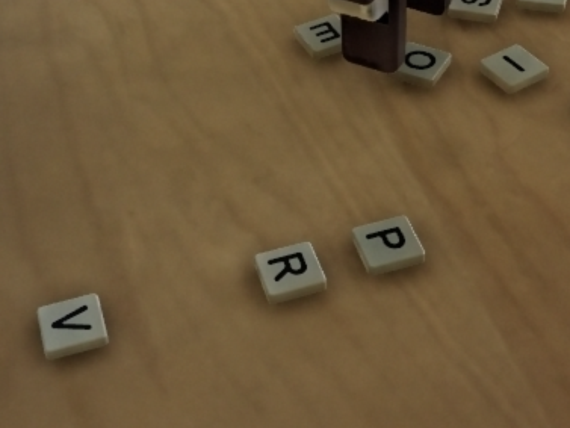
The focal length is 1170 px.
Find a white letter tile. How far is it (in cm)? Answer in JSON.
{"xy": [83, 328], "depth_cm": 34.5}
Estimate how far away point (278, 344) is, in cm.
34.3
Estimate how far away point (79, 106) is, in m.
0.427
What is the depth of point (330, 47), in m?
0.438
